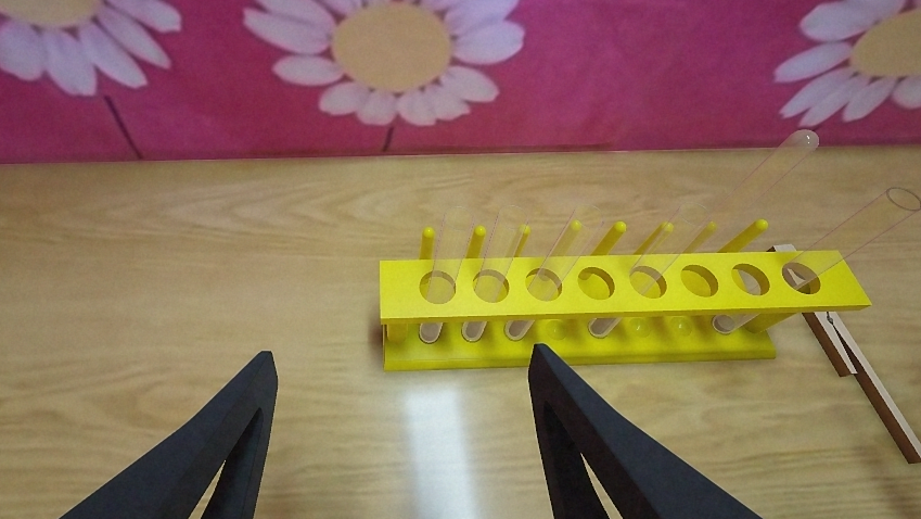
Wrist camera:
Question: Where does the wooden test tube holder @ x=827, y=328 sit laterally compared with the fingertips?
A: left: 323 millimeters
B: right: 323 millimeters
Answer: B: right: 323 millimeters

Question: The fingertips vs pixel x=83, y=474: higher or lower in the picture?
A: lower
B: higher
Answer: B: higher

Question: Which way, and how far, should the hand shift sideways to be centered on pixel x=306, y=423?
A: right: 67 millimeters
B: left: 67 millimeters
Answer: B: left: 67 millimeters

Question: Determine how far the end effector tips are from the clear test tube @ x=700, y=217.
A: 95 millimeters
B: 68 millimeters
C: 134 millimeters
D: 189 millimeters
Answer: D: 189 millimeters

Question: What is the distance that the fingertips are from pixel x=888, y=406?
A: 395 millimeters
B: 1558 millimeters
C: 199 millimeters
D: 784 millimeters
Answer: A: 395 millimeters

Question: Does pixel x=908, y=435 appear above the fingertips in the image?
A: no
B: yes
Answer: A: no

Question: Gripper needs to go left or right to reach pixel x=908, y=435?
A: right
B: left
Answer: A: right

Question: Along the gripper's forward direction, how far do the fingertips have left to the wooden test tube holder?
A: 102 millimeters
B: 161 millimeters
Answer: B: 161 millimeters

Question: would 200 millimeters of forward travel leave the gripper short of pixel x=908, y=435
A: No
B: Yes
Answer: A: No

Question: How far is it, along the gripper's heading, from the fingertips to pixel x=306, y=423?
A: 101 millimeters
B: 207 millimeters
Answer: A: 101 millimeters

